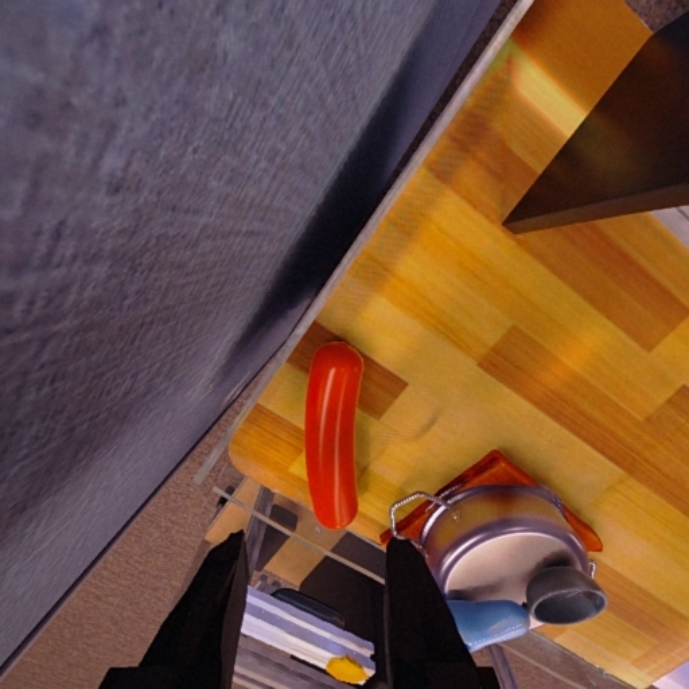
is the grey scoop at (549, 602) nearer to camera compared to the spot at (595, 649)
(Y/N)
Y

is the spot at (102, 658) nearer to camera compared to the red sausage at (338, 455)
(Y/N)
N

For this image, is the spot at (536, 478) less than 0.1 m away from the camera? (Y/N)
N

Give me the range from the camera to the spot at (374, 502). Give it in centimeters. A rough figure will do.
About 21 cm

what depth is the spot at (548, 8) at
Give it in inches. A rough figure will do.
About 5 in

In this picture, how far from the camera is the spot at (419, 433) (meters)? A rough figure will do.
About 0.20 m

